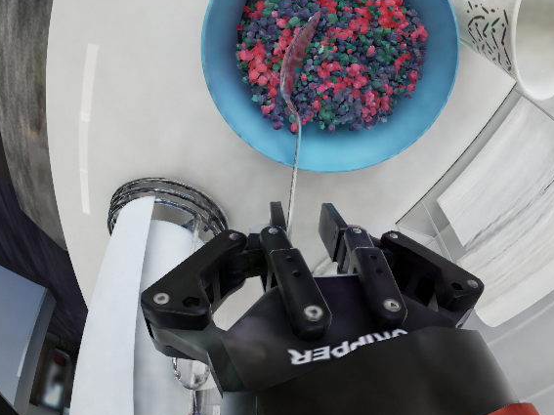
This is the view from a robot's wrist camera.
Input: Figure out the distance from the fingertips to the blue bowl near <413, 111>. Use centimeters.
Output: approximately 12.7 cm
Input: In this image, is the metal spoon less than 20 cm from the tips of the fingers?
Output: yes
Input: How far should I advance the hand so its fingertips are level with the black wire holder near <192, 221>? Use centimeters.
Output: approximately 10.3 cm
Input: I'd like the distance from the camera to the spot at <59, 159>. Use centimeters.
Output: approximately 27.2 cm
Input: Along the gripper's pointing direction, how far is the fingertip plane from the spot at <182, 62>? Use centimeters.
Output: approximately 7.7 cm
Input: What is the lateral distance, with direction, from the gripper tips to the black wire holder near <192, 221>? Use centimeters.
Output: 9.6 cm left
